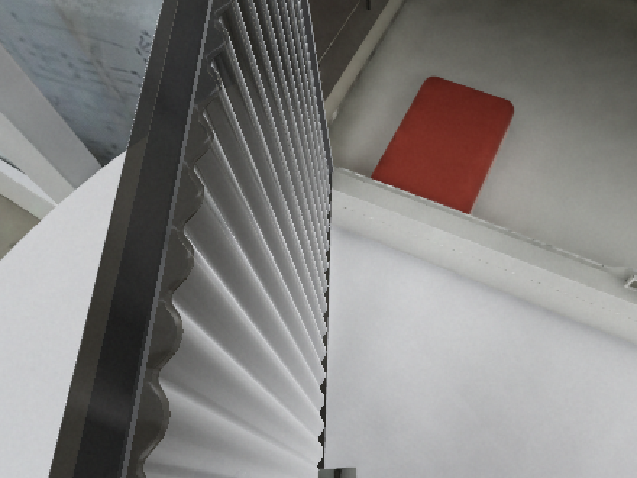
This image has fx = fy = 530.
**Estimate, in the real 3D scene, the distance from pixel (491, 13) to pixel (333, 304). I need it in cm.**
approx 27.4 cm

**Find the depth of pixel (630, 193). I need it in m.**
Approximately 0.333 m.

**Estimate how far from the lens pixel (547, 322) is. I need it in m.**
Approximately 0.308 m.

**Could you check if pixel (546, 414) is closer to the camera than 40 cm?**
yep

